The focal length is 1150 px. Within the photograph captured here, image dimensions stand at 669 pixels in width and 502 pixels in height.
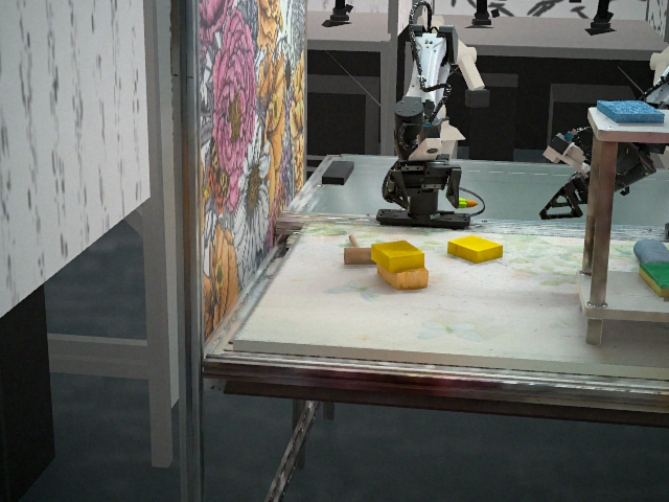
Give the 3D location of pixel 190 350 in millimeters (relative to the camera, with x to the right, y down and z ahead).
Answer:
(-224, 156, 1797)

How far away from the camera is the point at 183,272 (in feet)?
5.743

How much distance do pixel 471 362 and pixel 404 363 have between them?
0.349ft

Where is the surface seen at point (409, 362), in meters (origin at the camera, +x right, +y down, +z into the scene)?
(0.117, 0.174, 1.805)

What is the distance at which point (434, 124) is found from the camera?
2.247 m

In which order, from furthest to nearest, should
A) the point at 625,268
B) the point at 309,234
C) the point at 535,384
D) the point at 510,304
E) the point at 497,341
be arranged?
the point at 309,234, the point at 625,268, the point at 510,304, the point at 497,341, the point at 535,384

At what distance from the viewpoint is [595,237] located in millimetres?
1782

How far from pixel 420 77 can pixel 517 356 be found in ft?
2.429

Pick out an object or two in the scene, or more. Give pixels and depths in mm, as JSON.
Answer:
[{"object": "yellow cleaning sponge", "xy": [397, 250], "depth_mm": 2097}, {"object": "wooden mallet", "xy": [352, 254], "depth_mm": 2190}, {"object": "blue cleaning sponge", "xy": [630, 109], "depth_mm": 1810}, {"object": "orange cleaning sponge", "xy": [407, 282], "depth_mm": 2067}]

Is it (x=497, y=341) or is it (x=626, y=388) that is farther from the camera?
(x=497, y=341)

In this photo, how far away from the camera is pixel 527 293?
6.771 feet

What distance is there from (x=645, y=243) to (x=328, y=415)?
1.360m

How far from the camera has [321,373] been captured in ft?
5.800

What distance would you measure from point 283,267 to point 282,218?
344 mm

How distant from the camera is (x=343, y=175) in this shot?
2814mm

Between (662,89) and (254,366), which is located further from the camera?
(662,89)

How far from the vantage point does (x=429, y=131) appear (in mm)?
2097

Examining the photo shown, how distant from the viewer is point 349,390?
6.054 feet
